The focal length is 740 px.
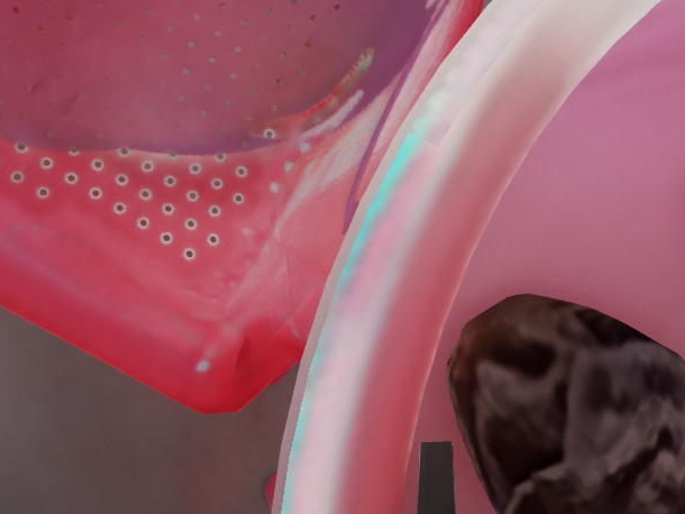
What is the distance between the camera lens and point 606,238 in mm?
248

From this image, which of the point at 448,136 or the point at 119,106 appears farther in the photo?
the point at 119,106

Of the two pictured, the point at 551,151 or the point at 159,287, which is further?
the point at 159,287

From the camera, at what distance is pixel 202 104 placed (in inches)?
18.09

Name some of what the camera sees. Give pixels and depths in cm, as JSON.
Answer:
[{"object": "pink plastic armchair", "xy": [262, 276], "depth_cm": 46.1}, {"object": "brown rag", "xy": [524, 407], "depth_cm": 22.6}]

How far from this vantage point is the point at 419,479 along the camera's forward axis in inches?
5.43

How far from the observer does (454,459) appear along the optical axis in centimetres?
24.8

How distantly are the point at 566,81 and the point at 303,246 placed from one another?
348 mm

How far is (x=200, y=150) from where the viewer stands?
461mm

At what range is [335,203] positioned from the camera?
0.47 m

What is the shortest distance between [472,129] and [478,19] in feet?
0.07

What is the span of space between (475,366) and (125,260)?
0.28 meters

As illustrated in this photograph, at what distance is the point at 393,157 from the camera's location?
12.2cm

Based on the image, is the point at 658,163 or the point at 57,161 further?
the point at 57,161

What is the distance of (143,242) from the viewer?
453 mm

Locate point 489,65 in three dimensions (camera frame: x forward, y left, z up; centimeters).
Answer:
(12.1, -2.5, 3.2)

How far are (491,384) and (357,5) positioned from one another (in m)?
0.31

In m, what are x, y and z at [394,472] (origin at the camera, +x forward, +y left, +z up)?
(0.124, -0.009, -0.035)
